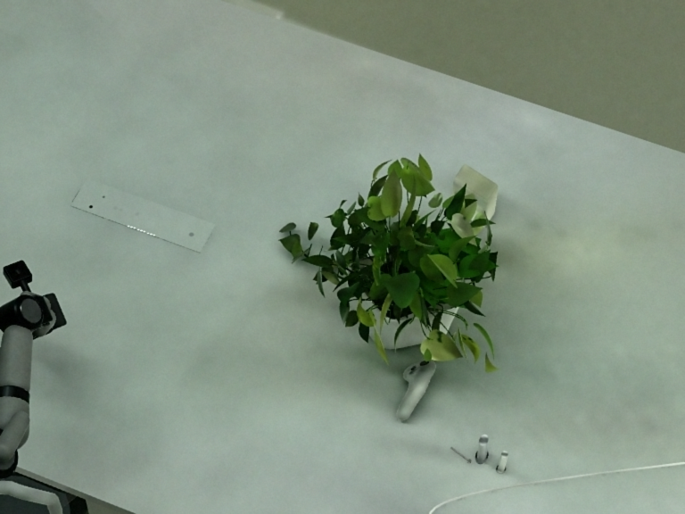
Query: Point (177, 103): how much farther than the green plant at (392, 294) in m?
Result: The additional distance from the camera to point (177, 103), beyond the green plant at (392, 294), is 0.63 meters.
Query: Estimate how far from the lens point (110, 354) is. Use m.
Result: Looking through the camera, point (110, 354) is about 3.67 meters away.
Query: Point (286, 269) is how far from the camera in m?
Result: Seen from the camera, point (286, 269) lies at a depth of 3.78 meters.
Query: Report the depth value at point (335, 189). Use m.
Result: Point (335, 189) lies at roughly 3.89 meters from the camera.
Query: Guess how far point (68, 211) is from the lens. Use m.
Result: In camera coordinates, point (68, 211) has a depth of 3.85 meters.
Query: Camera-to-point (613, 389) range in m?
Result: Point (613, 389) is at a depth of 3.63 meters.
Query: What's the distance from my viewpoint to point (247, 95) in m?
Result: Point (247, 95) lies at roughly 4.02 meters from the camera.
